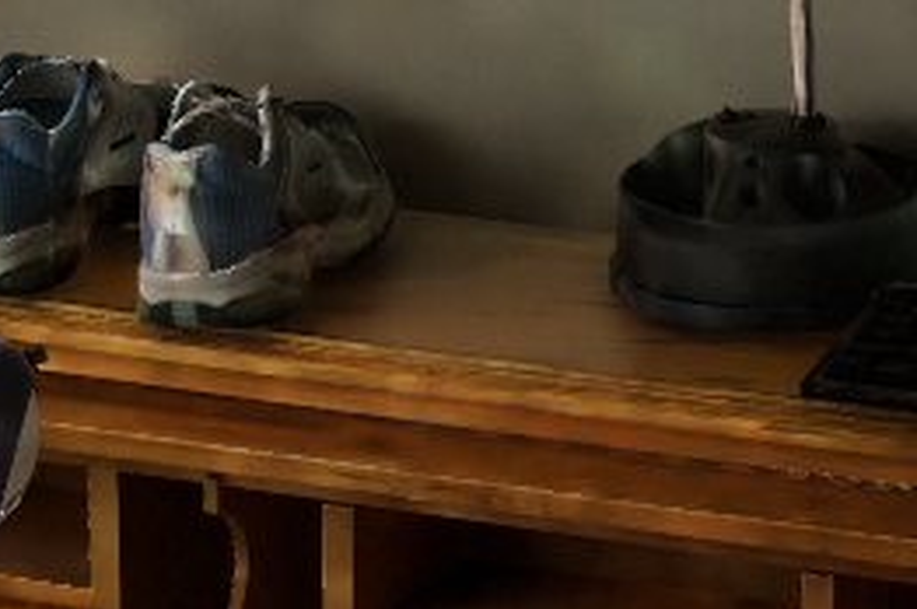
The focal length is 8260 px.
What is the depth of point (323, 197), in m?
4.378
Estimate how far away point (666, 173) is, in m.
4.375
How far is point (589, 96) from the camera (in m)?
4.483
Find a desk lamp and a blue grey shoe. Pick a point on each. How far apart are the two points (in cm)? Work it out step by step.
Desk lamp: pixel (827, 208), depth ≈ 429.8 cm
Blue grey shoe: pixel (260, 211), depth ≈ 430.4 cm
Offset in the image plane ≈ 29.5 cm
Depth offset = 430.4 - 429.8 = 0.6 cm
Distance = sqrt(offset in the image plane^2 + depth offset^2) = sqrt(29.5^2 + 0.6^2) = 29.5 cm
